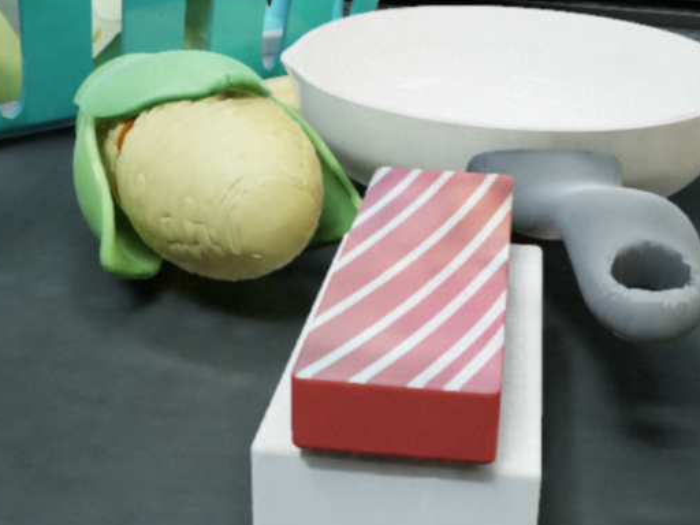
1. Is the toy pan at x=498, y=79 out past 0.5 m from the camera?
No
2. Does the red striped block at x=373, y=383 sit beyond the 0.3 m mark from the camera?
No
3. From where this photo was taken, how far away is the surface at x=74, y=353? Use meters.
0.207
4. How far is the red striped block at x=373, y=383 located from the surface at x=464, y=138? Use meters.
0.120
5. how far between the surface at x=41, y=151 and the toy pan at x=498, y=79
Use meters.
0.138
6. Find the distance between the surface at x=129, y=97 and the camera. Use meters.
0.225
